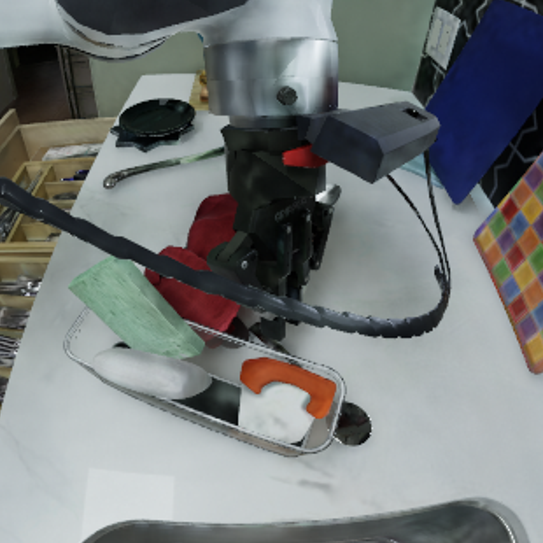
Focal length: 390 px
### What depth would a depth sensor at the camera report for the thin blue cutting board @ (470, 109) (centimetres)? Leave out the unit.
52.8

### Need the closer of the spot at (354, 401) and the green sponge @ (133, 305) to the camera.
green sponge @ (133, 305)

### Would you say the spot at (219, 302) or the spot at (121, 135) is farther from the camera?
spot at (121, 135)

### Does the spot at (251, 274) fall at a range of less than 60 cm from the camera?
yes

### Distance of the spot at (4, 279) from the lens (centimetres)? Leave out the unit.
62.2

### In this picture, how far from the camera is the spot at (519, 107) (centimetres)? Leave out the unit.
43.1

